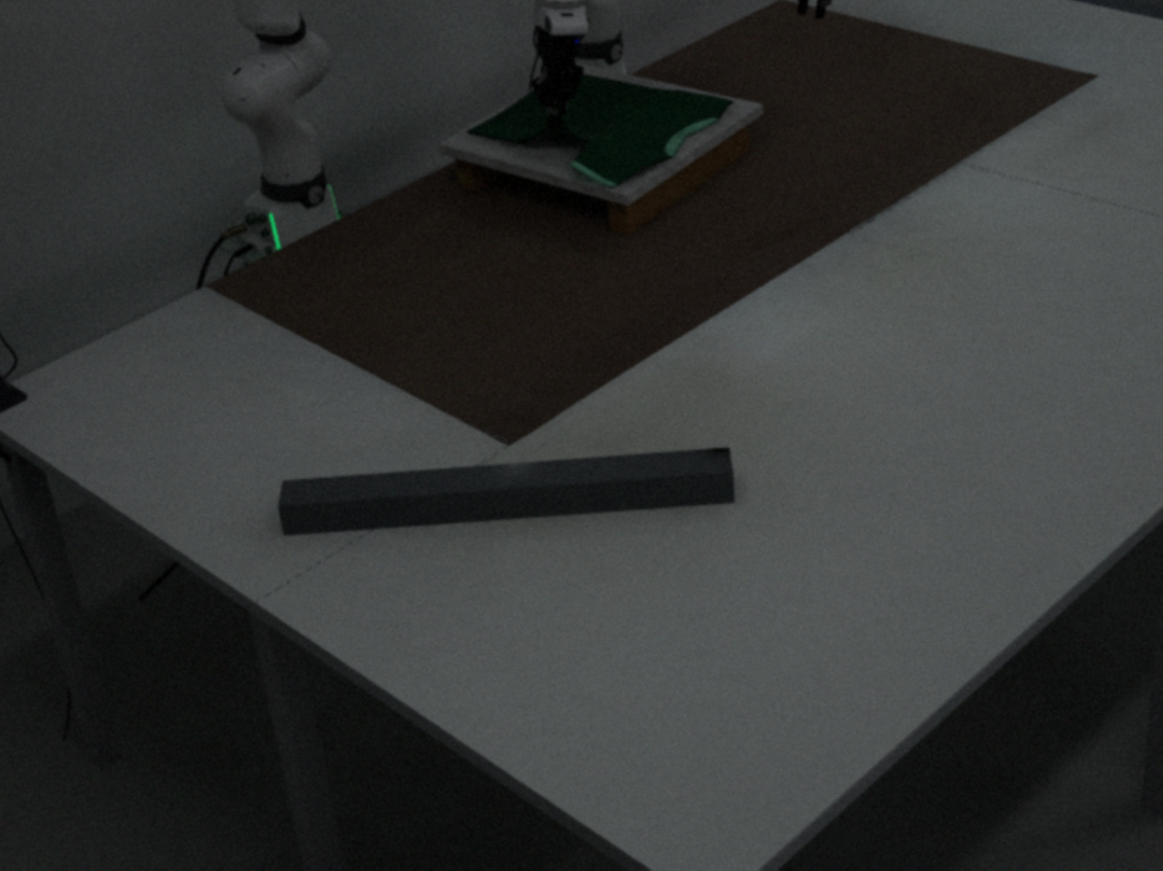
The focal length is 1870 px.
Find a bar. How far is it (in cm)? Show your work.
Location: (711, 487)
Edges: (278, 508), (733, 474)
Apparent size = sqrt((733 - 278)**2 + (508 - 474)**2) = 456 px
Physical size ~ 61.9 cm
Distance = focal length * physical size / apparent size = 1870 * 61.9 / 456 = 253.8 cm
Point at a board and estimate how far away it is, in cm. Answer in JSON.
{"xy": [646, 190], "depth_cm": 320.3}
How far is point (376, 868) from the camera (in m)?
3.029
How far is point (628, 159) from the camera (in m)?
3.251
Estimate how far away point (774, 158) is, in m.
3.436
